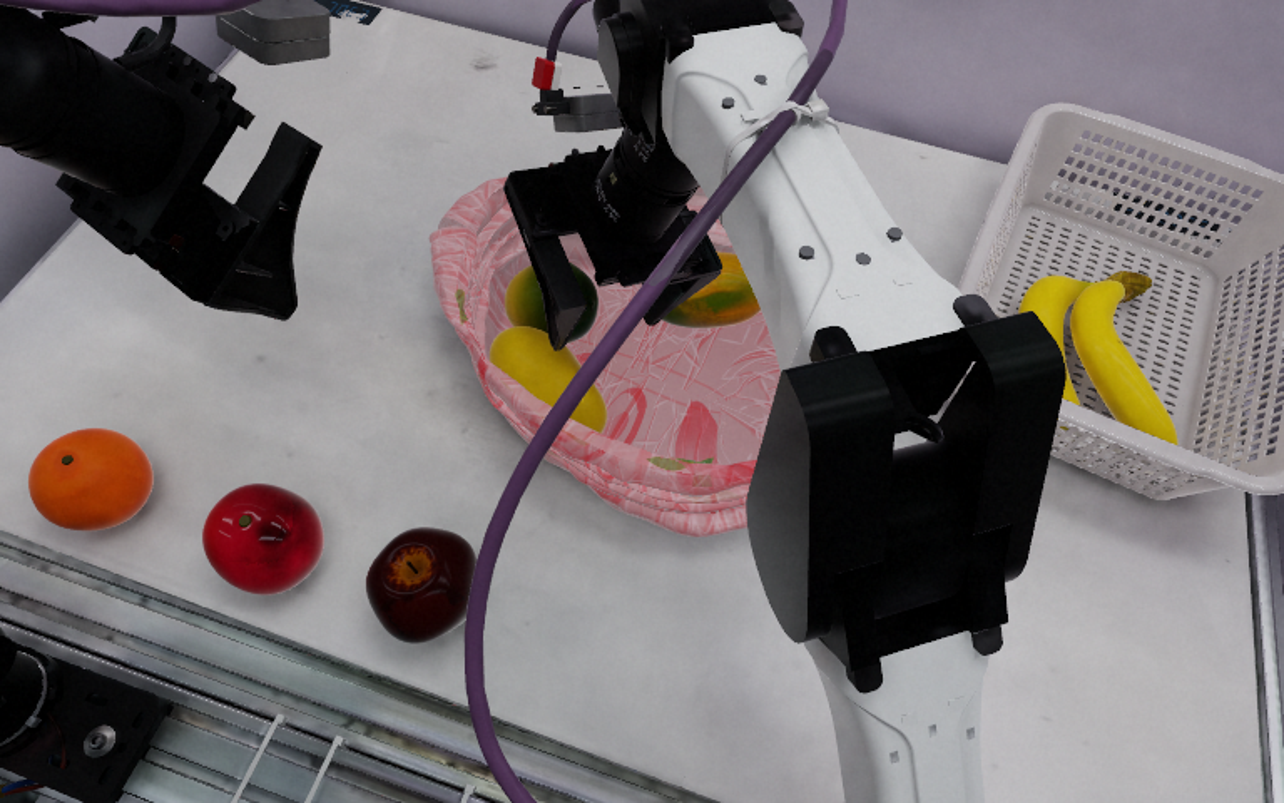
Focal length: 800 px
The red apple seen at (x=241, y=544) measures 82 millimetres across.
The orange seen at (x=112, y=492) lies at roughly 593 millimetres from the camera.
